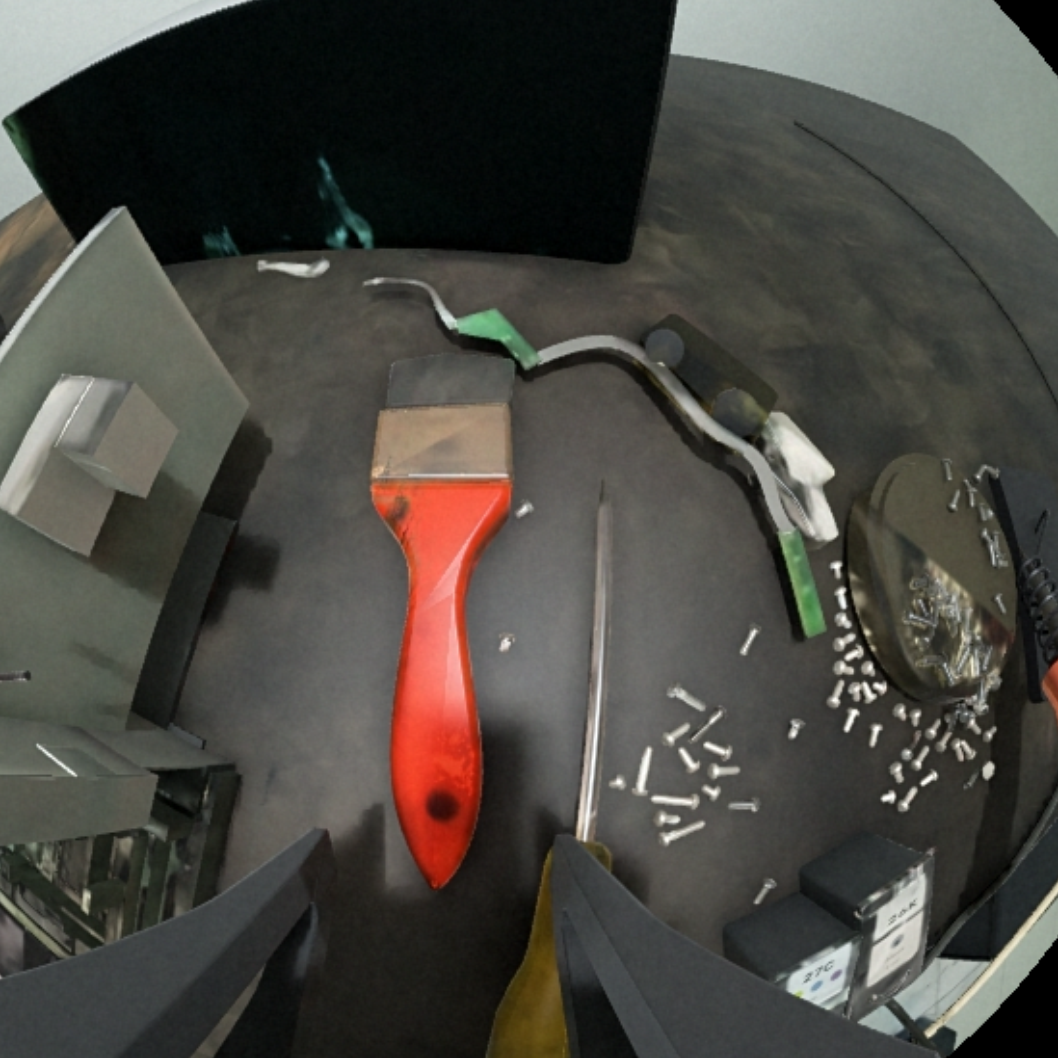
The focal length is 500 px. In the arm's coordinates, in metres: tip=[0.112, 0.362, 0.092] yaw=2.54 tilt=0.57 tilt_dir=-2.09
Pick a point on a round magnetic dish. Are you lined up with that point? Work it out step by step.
Round magnetic dish: pixel (920, 569)
Spot straight below the gripper: (460, 813)
Offset right in the image ≈ 0.171 m
Offset up in the image ≈ 0.060 m
Image right, in the arm's axes = (cos(yaw), sin(yaw)) = (cos(2.54), sin(2.54)) = (-0.824, 0.566)
Image up, in the arm's axes = (-sin(yaw), cos(yaw)) = (-0.566, -0.824)
Move = offset right × image right + offset up × image up = 0.171 × (-0.824, 0.566) + 0.060 × (-0.566, -0.824) = (-0.175, 0.047) m
Goal = tip + move = (0.112, 0.362) + (-0.175, 0.047) = (-0.063, 0.409) m
Length of the move = √((-0.175)² + 0.047²) = 0.181 m
Lined up (within 0.02 m)? 0.181 ≥ 0.02, so no
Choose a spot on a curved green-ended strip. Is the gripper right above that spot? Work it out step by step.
Curved green-ended strip: pixel (798, 575)
Spot straight below the gripper: (460, 813)
Offset right in the image ≈ 0.114 m
Offset up in the image ≈ 0.065 m
Image right, in the arm's axes = (cos(yaw), sin(yaw)) = (cos(2.54), sin(2.54)) = (-0.824, 0.566)
Image up, in the arm's axes = (-sin(yaw), cos(yaw)) = (-0.566, -0.824)
Move = offset right × image right + offset up × image up = 0.114 × (-0.824, 0.566) + 0.065 × (-0.566, -0.824) = (-0.131, 0.011) m
Goal = tip + move = (0.112, 0.362) + (-0.131, 0.011) = (-0.019, 0.373) m
Length of the move = √((-0.131)² + 0.011²) = 0.131 m
Lined up (within 0.02 m)? 0.131 ≥ 0.02, so no
